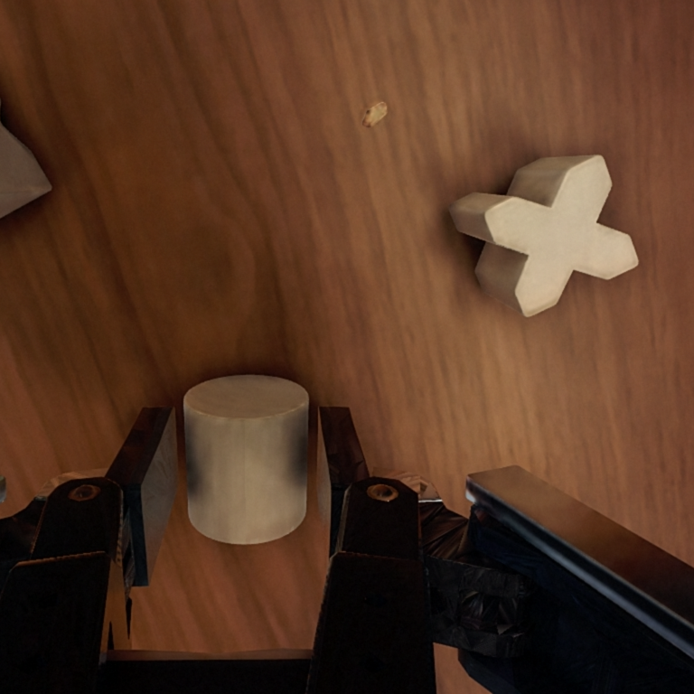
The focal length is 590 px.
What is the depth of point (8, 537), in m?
0.092
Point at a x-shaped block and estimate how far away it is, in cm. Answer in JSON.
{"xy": [537, 267], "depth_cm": 11.6}
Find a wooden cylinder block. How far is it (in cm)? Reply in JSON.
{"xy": [248, 458], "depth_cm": 12.4}
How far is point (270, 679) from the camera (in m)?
0.063
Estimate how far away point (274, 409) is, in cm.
12.6
